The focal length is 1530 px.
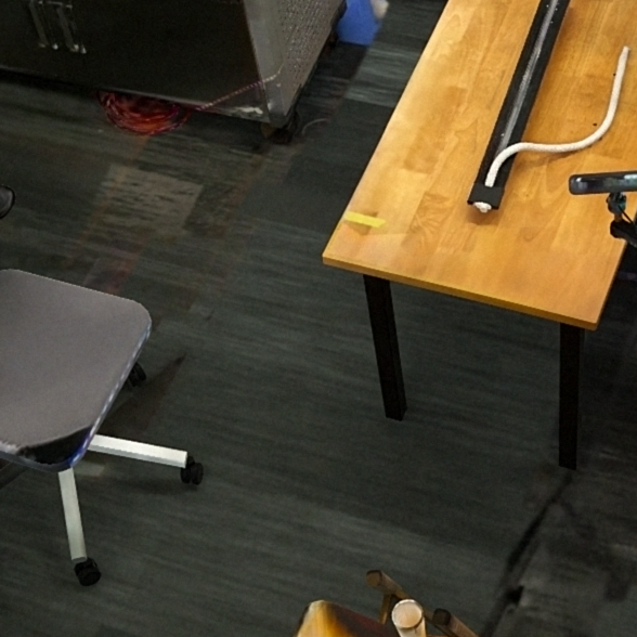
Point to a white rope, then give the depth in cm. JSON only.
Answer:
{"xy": [598, 133], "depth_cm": 335.0}

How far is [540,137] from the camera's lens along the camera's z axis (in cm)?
338.5

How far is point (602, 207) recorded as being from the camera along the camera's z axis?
3.248 metres

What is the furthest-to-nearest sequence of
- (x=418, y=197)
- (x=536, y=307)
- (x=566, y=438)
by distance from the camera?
(x=566, y=438) → (x=418, y=197) → (x=536, y=307)

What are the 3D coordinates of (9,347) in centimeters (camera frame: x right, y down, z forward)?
(-70.1, 6.5, 348.6)

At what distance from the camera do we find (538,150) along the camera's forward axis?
3.306 metres

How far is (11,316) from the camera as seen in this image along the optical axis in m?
3.538

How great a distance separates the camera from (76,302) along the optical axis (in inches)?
139.40

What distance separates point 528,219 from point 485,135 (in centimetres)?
25.9

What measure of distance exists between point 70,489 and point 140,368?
433 mm

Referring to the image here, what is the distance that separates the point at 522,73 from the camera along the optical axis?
11.240 feet

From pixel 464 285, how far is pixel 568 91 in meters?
0.591

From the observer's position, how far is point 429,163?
337.9cm

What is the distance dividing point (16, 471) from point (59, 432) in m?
0.444

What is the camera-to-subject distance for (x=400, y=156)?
340.1 centimetres

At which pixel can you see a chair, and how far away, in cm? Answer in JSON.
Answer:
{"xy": [79, 342], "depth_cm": 347.0}

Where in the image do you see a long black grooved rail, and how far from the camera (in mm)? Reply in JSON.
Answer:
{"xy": [544, 15], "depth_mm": 3522}

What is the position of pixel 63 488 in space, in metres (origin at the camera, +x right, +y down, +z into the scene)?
(-0.609, 0.404, 3.673)

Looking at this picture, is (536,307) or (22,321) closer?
(536,307)

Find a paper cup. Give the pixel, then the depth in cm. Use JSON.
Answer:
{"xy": [412, 615], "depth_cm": 270.3}

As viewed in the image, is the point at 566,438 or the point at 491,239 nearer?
the point at 491,239
